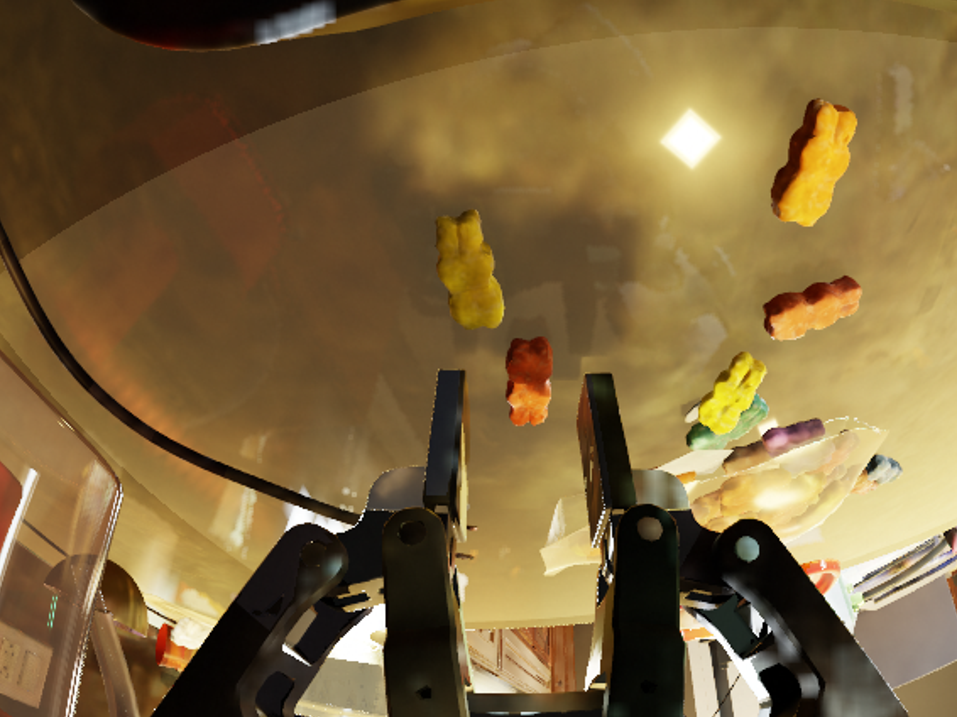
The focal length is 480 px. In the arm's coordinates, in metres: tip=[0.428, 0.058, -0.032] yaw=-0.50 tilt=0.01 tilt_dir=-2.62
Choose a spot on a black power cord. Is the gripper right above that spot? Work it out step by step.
Black power cord: at (22, 281)
Where the gripper would land: (526, 382)
Offset right in the image: about -0.173 m
Offset up in the image: about 0.038 m
Image right, in the arm's axes = (cos(yaw), sin(yaw)) = (cos(-0.50), sin(-0.50)) = (0.878, -0.479)
Image up, in the arm's axes = (-sin(yaw), cos(yaw)) = (0.479, 0.878)
Move = offset right * image right + offset up * image up = -0.173 * (0.878, -0.479) + 0.038 * (0.479, 0.878) = (-0.134, 0.116) m
Target = tip + move = (0.428, 0.058) + (-0.134, 0.116) = (0.294, 0.174) m
Distance to move = sqrt((-0.134)^2 + 0.116^2) = 0.177 m
Lined up (within 0.02 m)? 0.177 >= 0.02, so no
